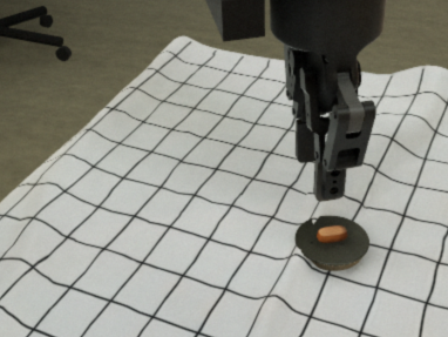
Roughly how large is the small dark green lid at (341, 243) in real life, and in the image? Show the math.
Actual span ~ 5.9 cm
Opposite edges: (295, 243), (369, 243)
Apparent span = 369 - 295 = 74 px
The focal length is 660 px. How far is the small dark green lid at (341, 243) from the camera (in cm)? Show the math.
Distance from the camera = focal length * actual span / apparent span = 660 * 5.9 / 74 = 52.6 cm
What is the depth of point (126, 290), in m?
0.521
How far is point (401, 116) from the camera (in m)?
0.679
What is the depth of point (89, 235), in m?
0.578
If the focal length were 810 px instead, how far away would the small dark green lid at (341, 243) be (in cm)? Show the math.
Distance from the camera = focal length * actual span / apparent span = 810 * 5.9 / 74 = 64.6 cm
